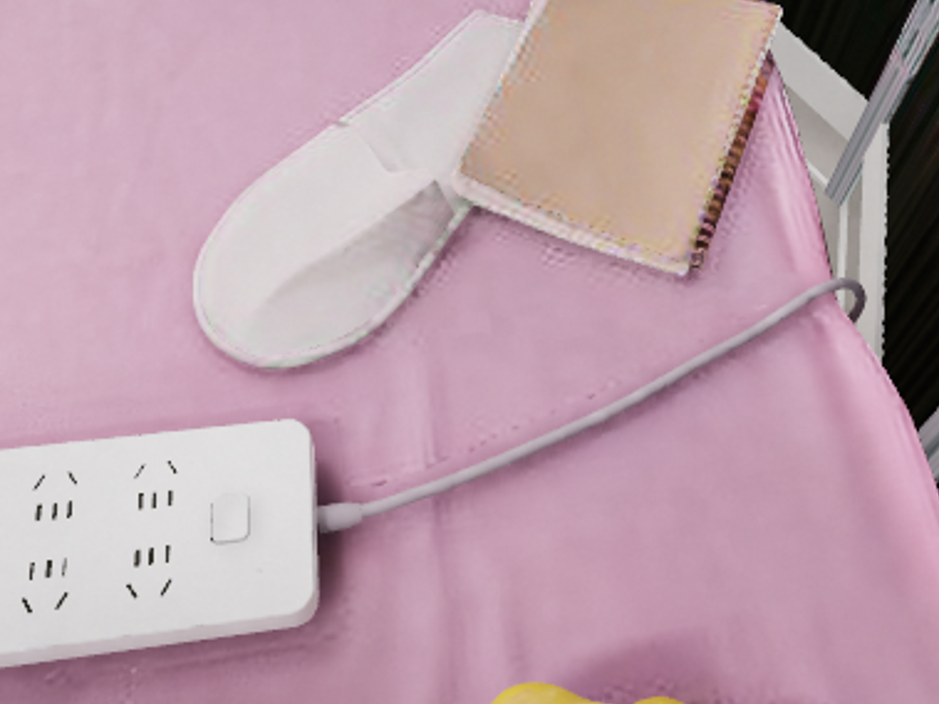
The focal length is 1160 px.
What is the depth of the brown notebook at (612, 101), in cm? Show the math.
Real size ≈ 15.5 cm
Edge pixels: (505, 64), (745, 148)
Size in the image = sqrt((745 - 505)^2 + (148 - 64)^2) = 254 px
Depth = focal length * real size / size in the image = 1160 * 15.5 / 254 = 70.8 cm
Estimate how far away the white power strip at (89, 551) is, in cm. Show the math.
Real size ≈ 9.4 cm
Edge pixels: (78, 441), (101, 654)
Size in the image = sqrt((101 - 78)^2 + (654 - 441)^2) = 214 px
Depth = focal length * real size / size in the image = 1160 * 9.4 / 214 = 51.0 cm
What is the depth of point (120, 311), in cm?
60.0
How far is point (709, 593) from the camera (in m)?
0.56
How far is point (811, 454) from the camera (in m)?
0.60
